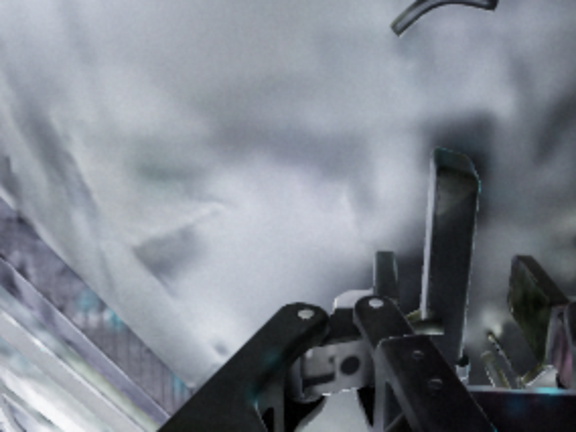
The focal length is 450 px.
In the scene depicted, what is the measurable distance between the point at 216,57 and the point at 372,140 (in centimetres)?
6.8

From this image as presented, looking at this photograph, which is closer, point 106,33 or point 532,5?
point 532,5

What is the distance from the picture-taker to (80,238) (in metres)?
0.235

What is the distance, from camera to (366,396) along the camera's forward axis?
0.122 m

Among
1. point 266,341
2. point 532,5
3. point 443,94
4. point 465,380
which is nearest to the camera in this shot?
point 266,341

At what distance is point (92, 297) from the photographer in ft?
0.821

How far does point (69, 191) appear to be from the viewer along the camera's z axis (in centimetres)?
22.0

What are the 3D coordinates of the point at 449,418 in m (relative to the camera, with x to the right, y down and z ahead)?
(0.028, 0.034, 0.076)

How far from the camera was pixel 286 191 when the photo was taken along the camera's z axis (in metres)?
0.201

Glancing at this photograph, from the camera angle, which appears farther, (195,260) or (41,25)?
(195,260)

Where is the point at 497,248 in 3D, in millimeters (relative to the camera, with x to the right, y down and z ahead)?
(99, 15, 199)

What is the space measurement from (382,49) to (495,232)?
9.8cm

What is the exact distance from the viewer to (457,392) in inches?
3.20

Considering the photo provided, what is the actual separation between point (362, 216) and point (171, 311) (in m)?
0.115

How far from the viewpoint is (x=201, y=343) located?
0.263m

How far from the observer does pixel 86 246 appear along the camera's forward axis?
237 millimetres

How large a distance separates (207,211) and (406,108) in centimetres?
10.0

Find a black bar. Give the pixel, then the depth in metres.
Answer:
(453, 289), 0.185 metres
